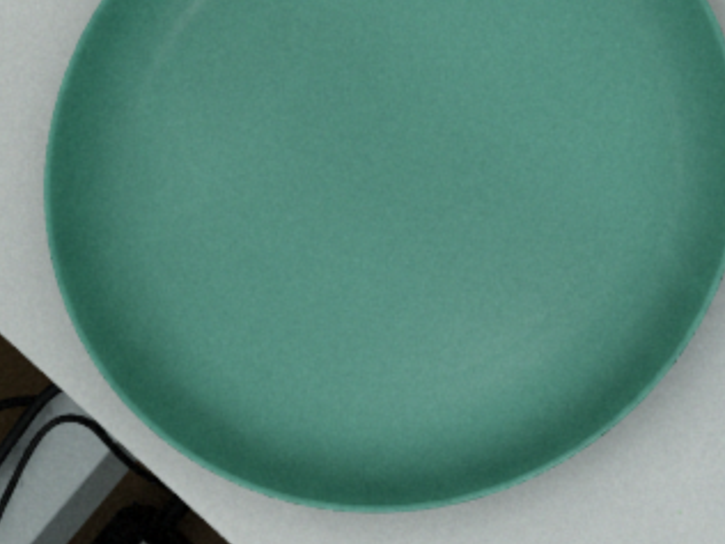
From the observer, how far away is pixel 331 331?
0.984ft

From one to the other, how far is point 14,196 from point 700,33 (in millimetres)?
216

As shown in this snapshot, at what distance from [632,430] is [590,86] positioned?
3.91 inches

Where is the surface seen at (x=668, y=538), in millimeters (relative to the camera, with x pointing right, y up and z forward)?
(82, -71, 276)

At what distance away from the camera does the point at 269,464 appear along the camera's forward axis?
28.8 centimetres

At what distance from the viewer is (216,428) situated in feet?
0.97

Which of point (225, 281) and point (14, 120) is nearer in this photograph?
point (225, 281)

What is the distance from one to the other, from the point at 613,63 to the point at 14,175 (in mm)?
191

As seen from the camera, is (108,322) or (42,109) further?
(42,109)

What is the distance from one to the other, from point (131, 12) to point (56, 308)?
0.09 meters

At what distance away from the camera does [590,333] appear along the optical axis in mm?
284

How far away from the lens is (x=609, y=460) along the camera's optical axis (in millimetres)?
283

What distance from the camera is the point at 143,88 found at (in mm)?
326

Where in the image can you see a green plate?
[400, 232]

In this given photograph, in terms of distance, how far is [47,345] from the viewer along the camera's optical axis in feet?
1.06

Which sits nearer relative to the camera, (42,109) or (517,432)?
(517,432)

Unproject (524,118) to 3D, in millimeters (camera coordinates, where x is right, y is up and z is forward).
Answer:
(48, 45, 300)

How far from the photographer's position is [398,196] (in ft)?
1.00
